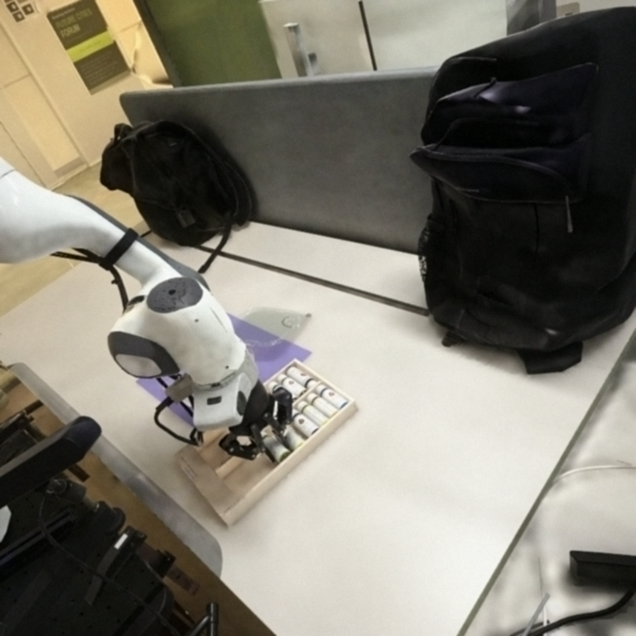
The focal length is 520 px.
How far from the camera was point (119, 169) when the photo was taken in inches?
61.65

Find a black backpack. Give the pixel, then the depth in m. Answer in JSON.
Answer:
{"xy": [187, 209], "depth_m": 1.502}

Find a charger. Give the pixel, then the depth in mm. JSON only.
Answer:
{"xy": [611, 565], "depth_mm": 573}

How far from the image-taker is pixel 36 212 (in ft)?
2.051

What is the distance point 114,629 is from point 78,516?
23.1cm

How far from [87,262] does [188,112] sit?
635 mm

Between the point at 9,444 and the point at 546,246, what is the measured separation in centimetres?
109.4

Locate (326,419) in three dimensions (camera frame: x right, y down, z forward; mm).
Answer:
(15, 171, 880)

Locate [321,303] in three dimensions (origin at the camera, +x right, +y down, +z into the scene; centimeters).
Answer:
(0.8, -3.3, 117.6)

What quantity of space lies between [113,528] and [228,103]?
1076 mm

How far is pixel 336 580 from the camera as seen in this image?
0.696m

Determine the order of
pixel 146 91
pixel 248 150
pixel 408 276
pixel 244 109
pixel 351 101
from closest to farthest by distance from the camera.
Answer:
pixel 351 101 < pixel 408 276 < pixel 244 109 < pixel 248 150 < pixel 146 91

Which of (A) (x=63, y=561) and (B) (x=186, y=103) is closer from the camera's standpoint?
(A) (x=63, y=561)

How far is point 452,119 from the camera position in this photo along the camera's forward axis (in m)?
0.736

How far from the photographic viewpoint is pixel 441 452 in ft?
2.603

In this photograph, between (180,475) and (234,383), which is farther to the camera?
(180,475)

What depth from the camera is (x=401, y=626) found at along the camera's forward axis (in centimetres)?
63.0

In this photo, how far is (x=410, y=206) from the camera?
1140mm

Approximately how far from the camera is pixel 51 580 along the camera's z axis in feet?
1.789
